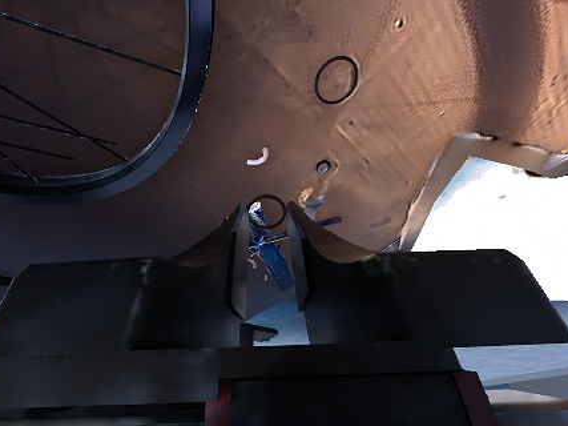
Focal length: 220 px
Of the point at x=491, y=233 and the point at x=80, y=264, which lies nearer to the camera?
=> the point at x=80, y=264
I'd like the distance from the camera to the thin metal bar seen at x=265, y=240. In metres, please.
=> 0.258 m
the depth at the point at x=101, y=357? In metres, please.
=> 0.025 m
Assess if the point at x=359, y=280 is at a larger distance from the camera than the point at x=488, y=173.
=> no
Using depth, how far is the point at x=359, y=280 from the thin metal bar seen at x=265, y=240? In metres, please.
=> 0.221 m
